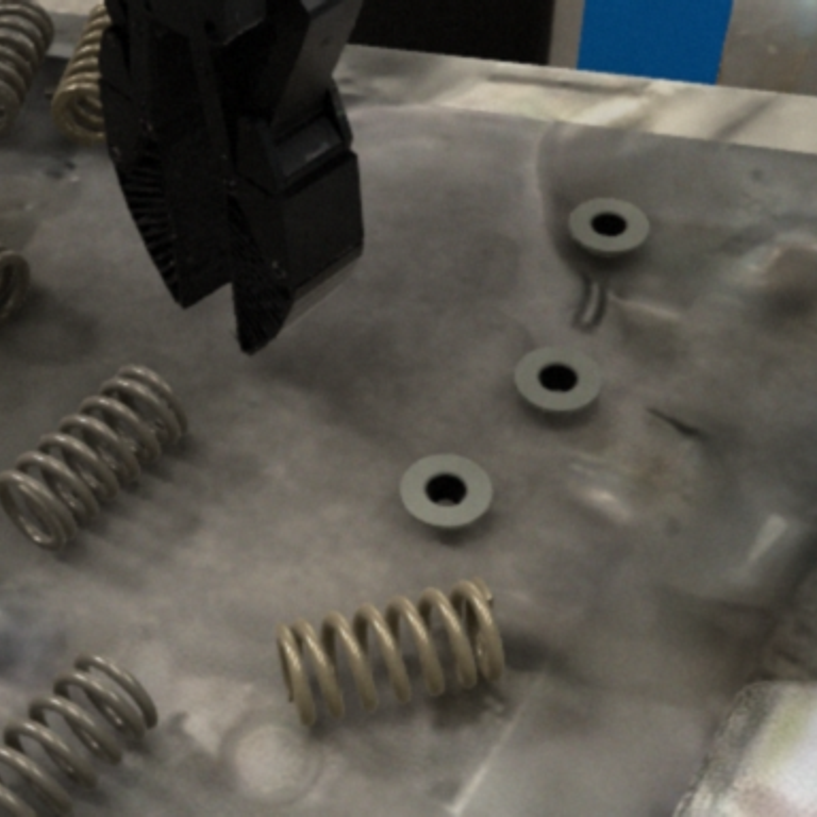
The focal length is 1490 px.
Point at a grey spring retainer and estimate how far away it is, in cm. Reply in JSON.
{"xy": [547, 367], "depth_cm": 43.4}
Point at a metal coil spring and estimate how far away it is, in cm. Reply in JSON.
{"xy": [18, 760], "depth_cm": 33.9}
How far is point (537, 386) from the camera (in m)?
0.427
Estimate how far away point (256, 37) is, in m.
0.357
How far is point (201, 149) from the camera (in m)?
0.408
